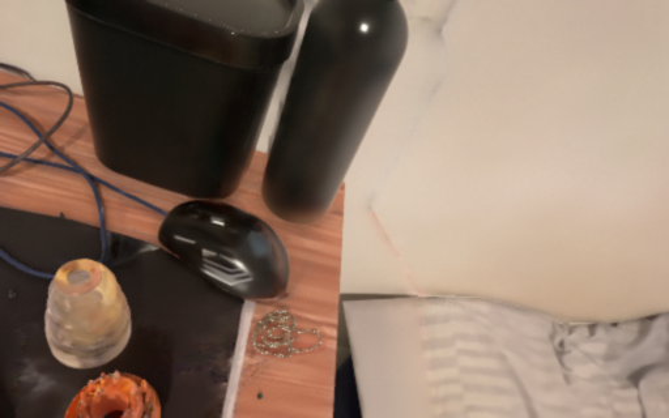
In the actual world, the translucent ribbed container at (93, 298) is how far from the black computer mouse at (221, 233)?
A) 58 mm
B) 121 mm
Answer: B
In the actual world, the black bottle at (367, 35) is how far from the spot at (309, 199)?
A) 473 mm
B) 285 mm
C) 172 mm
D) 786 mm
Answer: C
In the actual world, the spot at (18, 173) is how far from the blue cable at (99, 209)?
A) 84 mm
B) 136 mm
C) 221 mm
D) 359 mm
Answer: A
